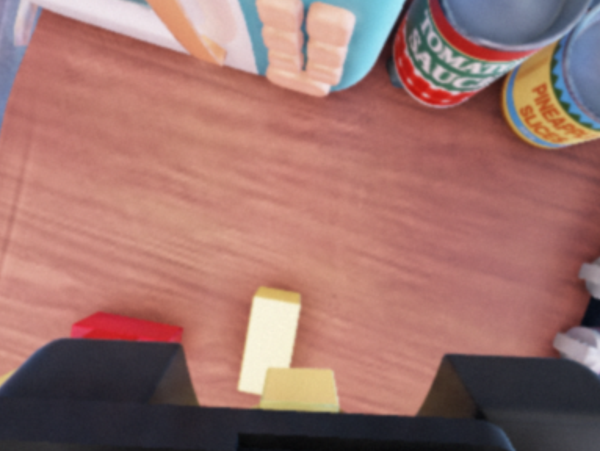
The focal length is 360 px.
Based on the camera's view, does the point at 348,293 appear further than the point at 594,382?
Yes

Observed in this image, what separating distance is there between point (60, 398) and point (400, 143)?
23.4 centimetres

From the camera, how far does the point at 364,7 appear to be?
131 millimetres

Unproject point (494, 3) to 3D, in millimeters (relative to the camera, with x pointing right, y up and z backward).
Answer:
(87, 100, -168)

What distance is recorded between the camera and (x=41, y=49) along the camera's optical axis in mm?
237

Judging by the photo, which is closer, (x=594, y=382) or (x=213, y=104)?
(x=594, y=382)

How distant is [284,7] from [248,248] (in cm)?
14.7

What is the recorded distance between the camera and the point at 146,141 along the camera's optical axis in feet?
0.79

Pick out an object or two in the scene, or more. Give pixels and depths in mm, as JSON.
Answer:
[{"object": "yellow rectangular block", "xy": [276, 321], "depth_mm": 215}]

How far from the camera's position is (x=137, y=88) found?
238 millimetres

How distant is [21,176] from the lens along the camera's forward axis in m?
0.24

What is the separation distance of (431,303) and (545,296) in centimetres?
7.6

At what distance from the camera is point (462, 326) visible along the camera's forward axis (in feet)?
0.81

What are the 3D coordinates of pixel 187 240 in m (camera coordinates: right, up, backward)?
(-0.078, -0.011, -0.242)

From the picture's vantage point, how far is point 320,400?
0.13 m

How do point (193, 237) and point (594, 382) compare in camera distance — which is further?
point (193, 237)

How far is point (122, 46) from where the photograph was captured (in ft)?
0.78

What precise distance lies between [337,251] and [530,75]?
0.15 metres
